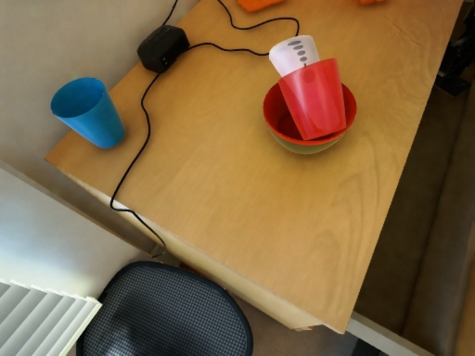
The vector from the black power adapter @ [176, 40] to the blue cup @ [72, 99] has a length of 0.21 metres.
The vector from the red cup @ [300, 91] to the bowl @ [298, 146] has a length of 0.07 metres.
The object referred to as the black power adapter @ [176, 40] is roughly 0.10 metres long.
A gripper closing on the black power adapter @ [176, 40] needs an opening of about 0.07 metres.
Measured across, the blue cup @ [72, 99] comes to 0.07 metres.
